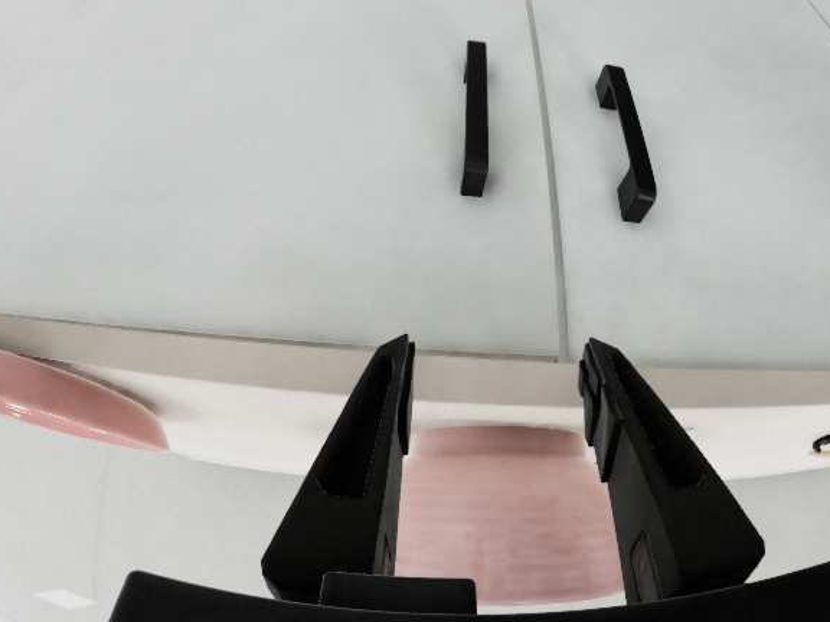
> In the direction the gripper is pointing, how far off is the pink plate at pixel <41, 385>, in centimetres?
0.6 cm
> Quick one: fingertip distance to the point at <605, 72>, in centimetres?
21.0 cm
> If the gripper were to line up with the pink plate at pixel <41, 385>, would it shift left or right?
left
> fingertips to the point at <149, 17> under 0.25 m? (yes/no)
no
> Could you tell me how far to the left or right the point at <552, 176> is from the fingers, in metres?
right 0.039 m
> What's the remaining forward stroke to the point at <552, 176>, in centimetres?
14.4 cm
